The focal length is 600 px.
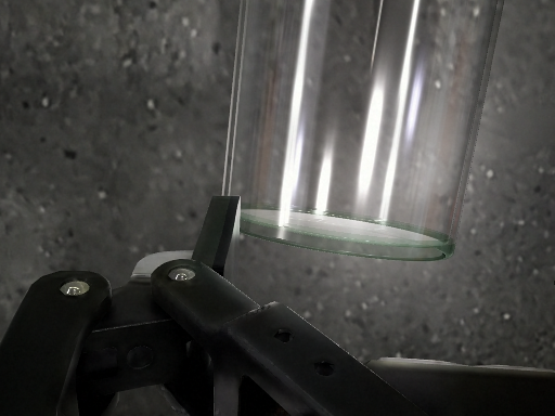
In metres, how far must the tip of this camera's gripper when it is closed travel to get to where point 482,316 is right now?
0.093

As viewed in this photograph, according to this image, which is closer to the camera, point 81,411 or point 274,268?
point 81,411

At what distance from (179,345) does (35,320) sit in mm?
27

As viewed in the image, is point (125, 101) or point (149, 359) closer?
point (149, 359)

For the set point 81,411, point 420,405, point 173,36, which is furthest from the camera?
point 173,36

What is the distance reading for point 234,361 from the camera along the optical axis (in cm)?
9.2

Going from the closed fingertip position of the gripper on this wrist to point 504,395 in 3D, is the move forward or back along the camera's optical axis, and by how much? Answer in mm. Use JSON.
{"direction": "back", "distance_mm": 79}

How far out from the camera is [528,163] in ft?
0.771

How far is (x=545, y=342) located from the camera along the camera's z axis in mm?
239

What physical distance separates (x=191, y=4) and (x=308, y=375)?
18.1 cm

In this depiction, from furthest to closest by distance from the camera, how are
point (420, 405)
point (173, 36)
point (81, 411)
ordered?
1. point (173, 36)
2. point (81, 411)
3. point (420, 405)

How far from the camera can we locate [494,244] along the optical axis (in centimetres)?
23.7

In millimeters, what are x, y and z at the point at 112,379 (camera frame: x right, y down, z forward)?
(-30, 32, 111)

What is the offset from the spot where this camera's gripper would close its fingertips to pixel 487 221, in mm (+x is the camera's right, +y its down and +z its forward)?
(50, 3, 66)

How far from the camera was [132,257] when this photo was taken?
0.767 ft

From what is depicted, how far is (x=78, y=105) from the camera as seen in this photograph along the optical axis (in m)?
0.230

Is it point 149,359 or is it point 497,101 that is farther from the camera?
point 497,101

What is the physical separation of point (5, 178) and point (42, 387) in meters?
0.168

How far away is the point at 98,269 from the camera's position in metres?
0.234

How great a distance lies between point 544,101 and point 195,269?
0.581 ft

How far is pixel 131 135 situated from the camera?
23.1 cm

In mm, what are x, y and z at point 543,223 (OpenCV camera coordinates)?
(104, 6, 236)

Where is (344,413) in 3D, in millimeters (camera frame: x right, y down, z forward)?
(8, 26, 77)

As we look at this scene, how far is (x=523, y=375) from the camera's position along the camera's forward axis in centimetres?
9.5

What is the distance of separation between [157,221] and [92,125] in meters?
0.044

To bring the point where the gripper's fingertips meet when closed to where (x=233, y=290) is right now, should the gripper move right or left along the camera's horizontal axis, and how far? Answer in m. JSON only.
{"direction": "left", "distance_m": 0.041}

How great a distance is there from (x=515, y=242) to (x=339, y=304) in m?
0.073
